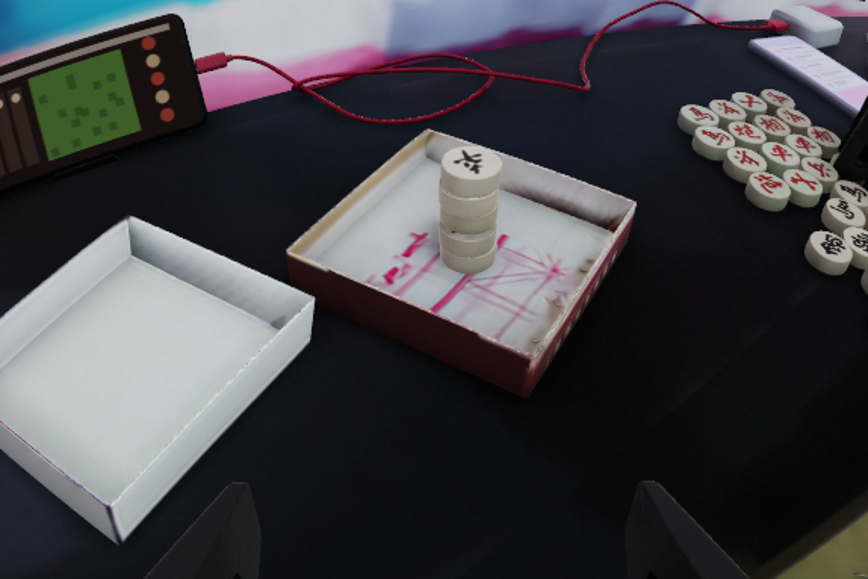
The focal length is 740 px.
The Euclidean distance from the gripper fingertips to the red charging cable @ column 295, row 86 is 39.1cm.
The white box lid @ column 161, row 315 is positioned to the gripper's left.
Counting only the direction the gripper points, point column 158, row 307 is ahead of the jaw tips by 19.6cm.
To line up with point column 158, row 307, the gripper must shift left.
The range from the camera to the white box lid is 32.7cm.
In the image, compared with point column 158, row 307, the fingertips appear lower.
